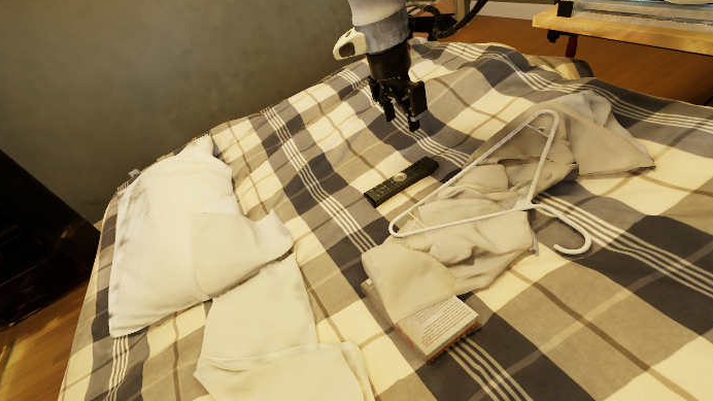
Question: depth check: the white pillow at pixel (158, 281) beyond the paperback book at pixel (450, 322)? Answer yes or no.
Answer: Yes.

Question: From this vantage point, how far off is the remote at pixel (427, 169) (millimetres)? Digits only.
Answer: 826

Question: need distance the point at (668, 236) to the white clothes hanger at pixel (522, 202)
Use millimetres. Digits only.
Answer: 188

